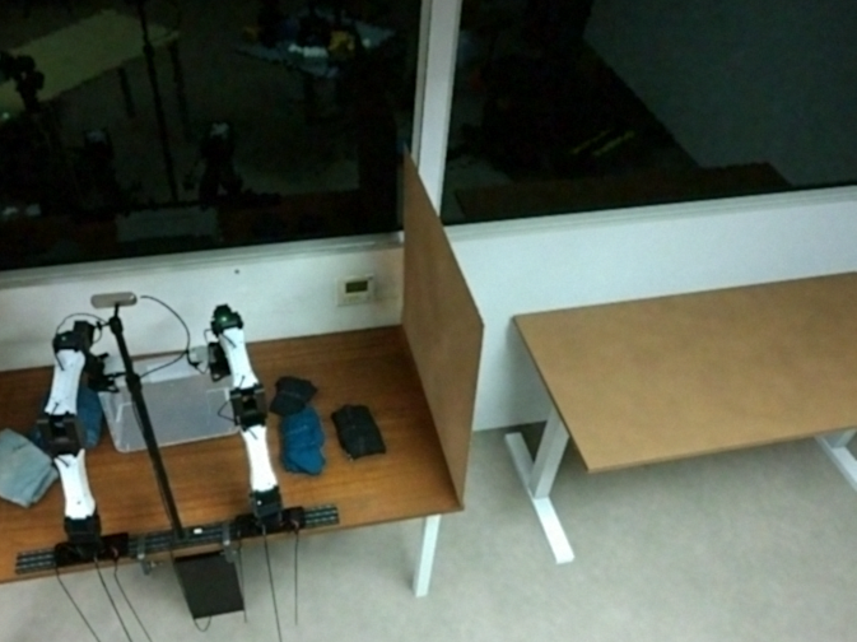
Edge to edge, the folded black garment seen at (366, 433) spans 0.13 m.
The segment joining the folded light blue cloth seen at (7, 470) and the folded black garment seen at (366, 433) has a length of 1.09 m.
